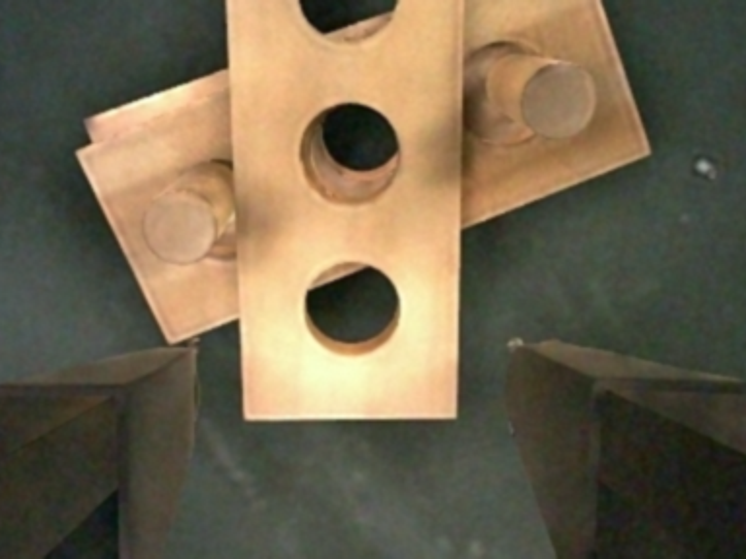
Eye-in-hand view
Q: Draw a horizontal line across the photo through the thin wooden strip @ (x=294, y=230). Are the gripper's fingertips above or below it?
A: below
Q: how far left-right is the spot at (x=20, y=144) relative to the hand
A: 4.8 cm left
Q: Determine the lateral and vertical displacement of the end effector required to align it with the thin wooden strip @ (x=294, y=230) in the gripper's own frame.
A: 0.8 cm left, 1.4 cm up
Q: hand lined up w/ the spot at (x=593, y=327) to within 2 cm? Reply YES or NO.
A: NO
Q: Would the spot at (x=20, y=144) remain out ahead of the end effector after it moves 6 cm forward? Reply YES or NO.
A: NO
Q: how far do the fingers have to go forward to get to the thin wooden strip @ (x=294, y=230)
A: 0.8 cm
